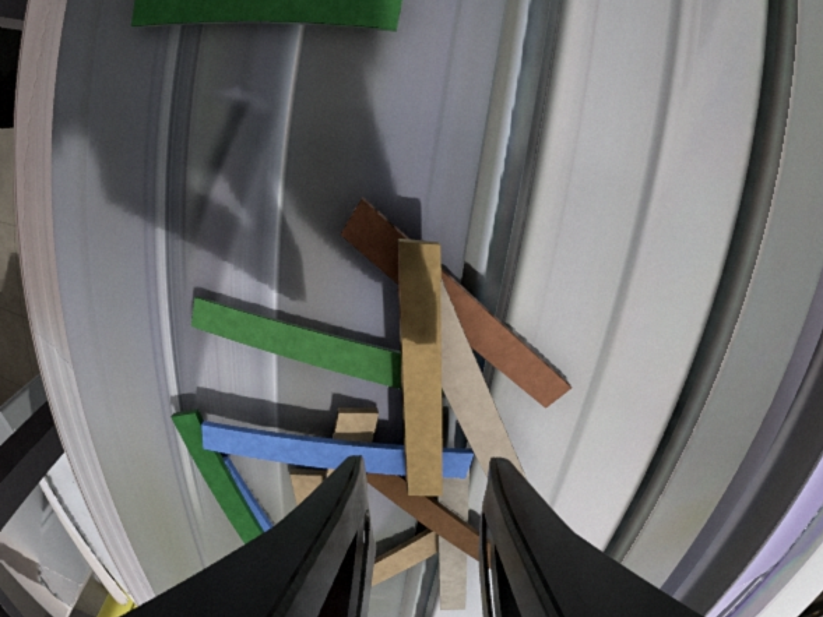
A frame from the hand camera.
1. Q: in the gripper frame, how should the end effector translate to align with the green bar near 203,318? Reply in plain English.
Shift 0.065 m left and 0.021 m up.
2. Tell me the distance from the viewpoint to the green bar near 203,318. Reply in plain English.
0.120 m, roughly.
3. Tell me the distance from the viewpoint to the golden tan bar near 424,413. Reply in plain English.
That's 0.124 m.
4. How far does the TCP still need to travel forward to reach the level of the blue bar near 394,457? Reply in plain English.
About 0.035 m.
5. Would the gripper still be short of pixel 707,568 after advancing 0.07 m in the direction it points? Reply YES or NO.
NO
6. In which lateral direction, left or right, does pixel 707,568 sit relative to the gripper? Reply in plain English.
The answer is right.
